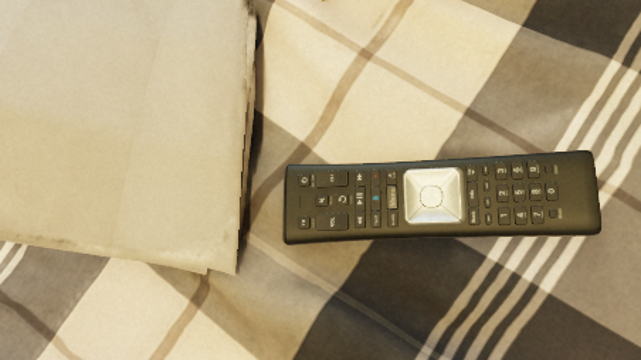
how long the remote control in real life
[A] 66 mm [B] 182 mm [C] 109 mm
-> [B] 182 mm
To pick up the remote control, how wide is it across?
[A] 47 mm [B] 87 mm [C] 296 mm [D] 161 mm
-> [A] 47 mm
